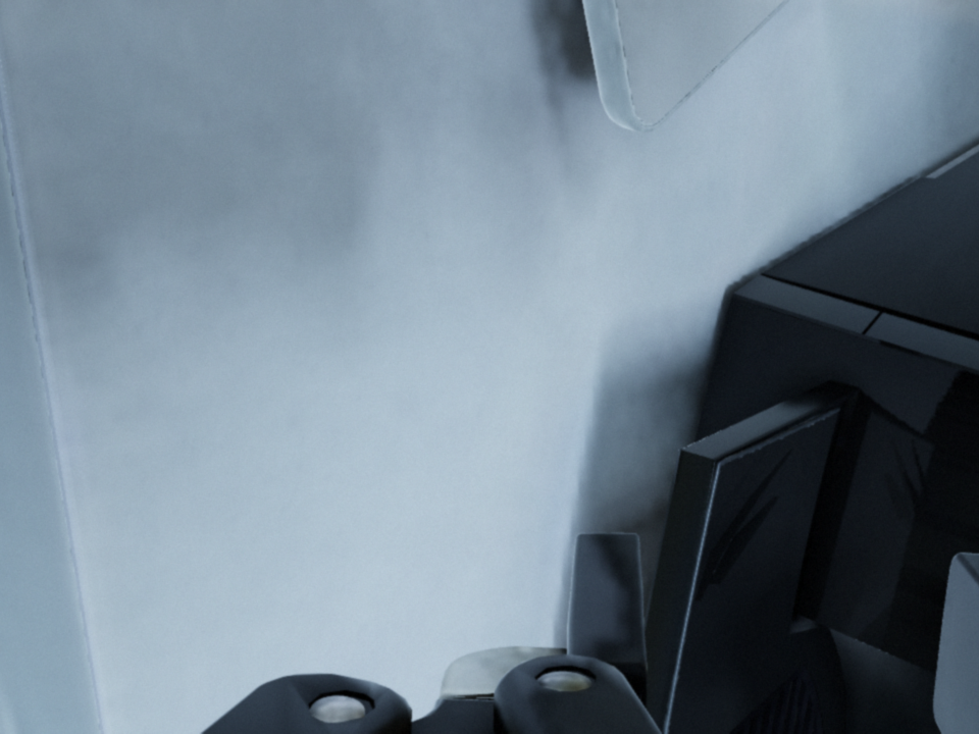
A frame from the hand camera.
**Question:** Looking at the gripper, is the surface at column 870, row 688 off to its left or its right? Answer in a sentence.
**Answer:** Pretty sure it's right.

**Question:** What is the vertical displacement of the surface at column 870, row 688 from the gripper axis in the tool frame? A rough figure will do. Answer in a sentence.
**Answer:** Shift 10 cm down to line up.

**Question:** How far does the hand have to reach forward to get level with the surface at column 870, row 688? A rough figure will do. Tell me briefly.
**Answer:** Around 18 cm to go.

